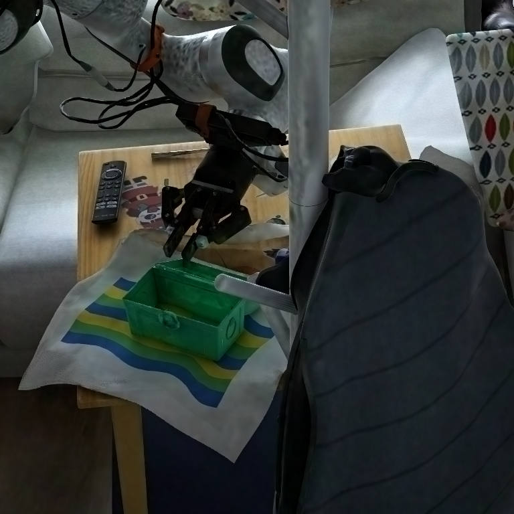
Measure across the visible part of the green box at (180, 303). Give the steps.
Physical span ≈ 15.0 cm
Opposite edges: (131, 288), (243, 322)
Apparent span = √((243 - 131)² + (322 - 288)²) = 117 px
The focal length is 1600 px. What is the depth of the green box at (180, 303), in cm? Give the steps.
Distance = focal length × physical span / apparent span = 1600 × 15.0 / 117 = 205.1 cm
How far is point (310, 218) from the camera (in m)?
1.537
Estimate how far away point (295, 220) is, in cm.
154.4
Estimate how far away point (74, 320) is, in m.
2.097
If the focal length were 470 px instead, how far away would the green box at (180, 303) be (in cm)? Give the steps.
Distance = focal length × physical span / apparent span = 470 × 15.0 / 117 = 60.3 cm
